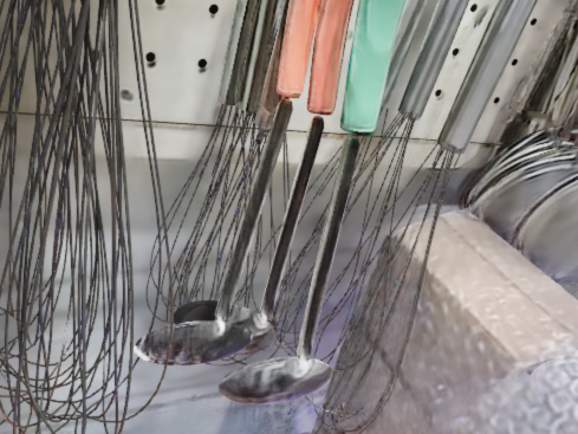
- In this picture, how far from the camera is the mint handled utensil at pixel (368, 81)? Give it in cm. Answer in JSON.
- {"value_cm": 25.2}
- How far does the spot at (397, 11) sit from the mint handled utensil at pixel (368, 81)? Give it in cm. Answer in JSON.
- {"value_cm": 2.9}
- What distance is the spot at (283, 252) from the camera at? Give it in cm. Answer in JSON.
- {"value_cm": 31.7}
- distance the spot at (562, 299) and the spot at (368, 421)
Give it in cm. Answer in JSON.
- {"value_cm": 14.3}
